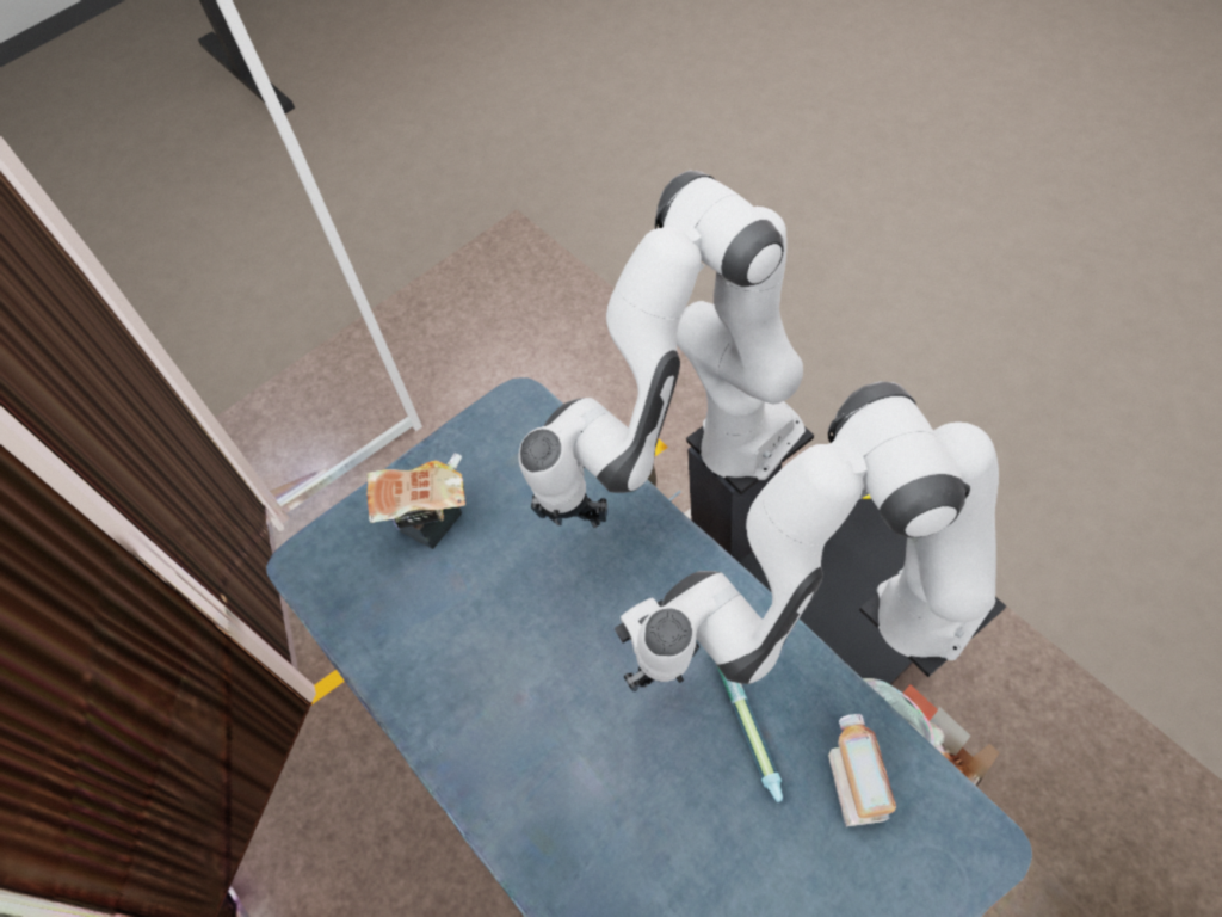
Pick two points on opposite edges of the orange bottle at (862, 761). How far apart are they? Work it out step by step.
Physical size ≈ 14.7 cm
Opposite edges: (852, 724), (878, 815)
Size in pixels = √((878 - 852)² + (815 - 724)²) = 95 px
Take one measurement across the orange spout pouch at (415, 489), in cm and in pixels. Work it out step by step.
Physical size ≈ 18.5 cm
Opposite edges: (367, 498), (462, 481)
Size in pixels = √((462 - 367)² + (498 - 481)²) = 97 px
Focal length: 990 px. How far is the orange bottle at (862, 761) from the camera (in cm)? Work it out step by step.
Distance from the camera = focal length × physical size / size in pixels = 990 × 14.7 / 95 = 153.2 cm
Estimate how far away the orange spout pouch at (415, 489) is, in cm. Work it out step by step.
Distance from the camera = focal length × physical size / size in pixels = 990 × 18.5 / 97 = 188.8 cm
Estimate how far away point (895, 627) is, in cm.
177.6
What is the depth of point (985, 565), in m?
1.455
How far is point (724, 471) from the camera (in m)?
2.017
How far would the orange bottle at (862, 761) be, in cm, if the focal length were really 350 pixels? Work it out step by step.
Distance from the camera = focal length × physical size / size in pixels = 350 × 14.7 / 95 = 54.2 cm
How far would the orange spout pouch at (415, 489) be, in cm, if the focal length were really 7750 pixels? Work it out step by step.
Distance from the camera = focal length × physical size / size in pixels = 7750 × 18.5 / 97 = 1478.1 cm
